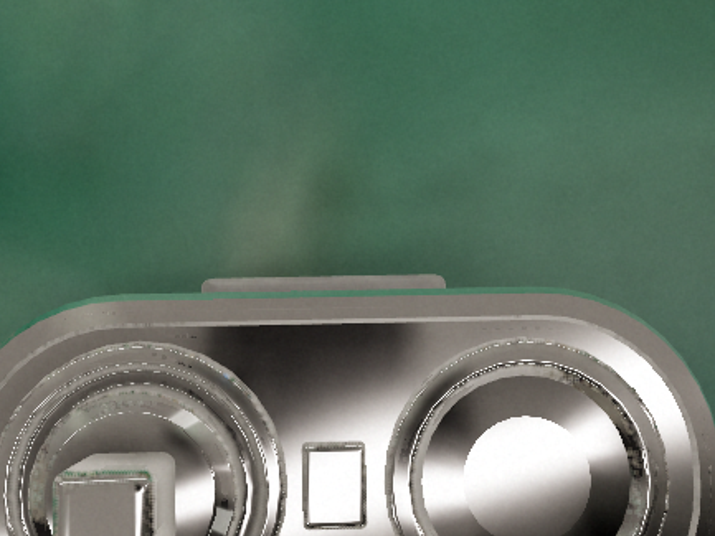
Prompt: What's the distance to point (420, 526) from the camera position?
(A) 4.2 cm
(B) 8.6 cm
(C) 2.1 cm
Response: B

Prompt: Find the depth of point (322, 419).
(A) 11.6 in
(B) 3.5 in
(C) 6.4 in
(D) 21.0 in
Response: B

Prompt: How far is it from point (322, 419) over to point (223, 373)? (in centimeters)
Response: 1.0 cm

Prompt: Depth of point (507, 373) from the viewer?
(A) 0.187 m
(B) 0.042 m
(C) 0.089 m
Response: C

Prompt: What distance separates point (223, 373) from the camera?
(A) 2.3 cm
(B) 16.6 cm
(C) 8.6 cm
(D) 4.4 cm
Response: C

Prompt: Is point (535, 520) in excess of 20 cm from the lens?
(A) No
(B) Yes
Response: A

